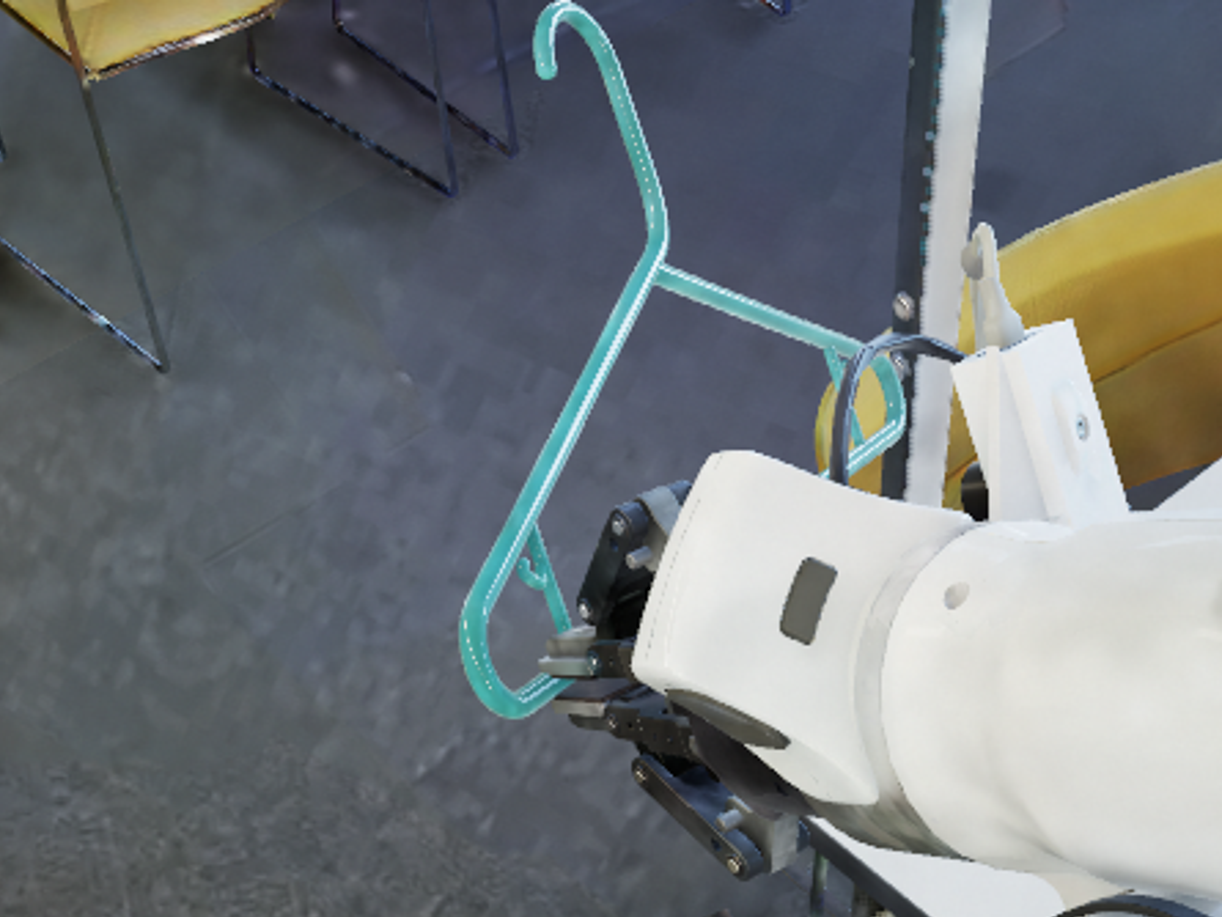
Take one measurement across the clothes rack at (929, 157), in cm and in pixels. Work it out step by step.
True size ≈ 3.2 cm
Edges: (903, 167), (974, 174)
Size in the image = √((974 − 903)² + (174 − 167)²) = 71 px
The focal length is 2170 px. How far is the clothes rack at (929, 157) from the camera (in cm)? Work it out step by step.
Depth = focal length × true size ÷ size in the image = 2170 × 3.2 ÷ 71 = 97.8 cm
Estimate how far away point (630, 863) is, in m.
2.083
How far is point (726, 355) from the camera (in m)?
2.570
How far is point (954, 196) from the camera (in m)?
1.016
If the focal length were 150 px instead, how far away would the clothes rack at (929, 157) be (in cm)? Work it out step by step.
Depth = focal length × true size ÷ size in the image = 150 × 3.2 ÷ 71 = 6.8 cm
